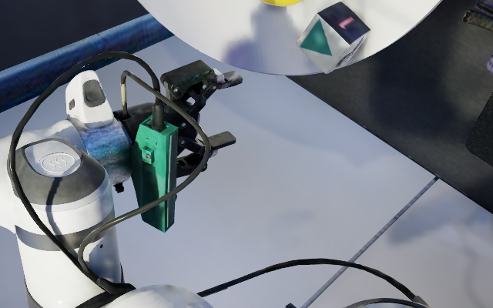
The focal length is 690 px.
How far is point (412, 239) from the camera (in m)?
1.885
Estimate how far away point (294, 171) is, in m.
1.985
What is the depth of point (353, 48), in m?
1.153
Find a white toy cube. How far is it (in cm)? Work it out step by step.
Position in the image: (321, 46)
Endpoints: (310, 59), (355, 13)
Apparent size = sqrt((355 - 310)^2 + (59 - 13)^2) = 64 px
True size ≈ 10.7 cm
Distance from the camera = focal length * true size / apparent size = 690 * 10.7 / 64 = 115.4 cm
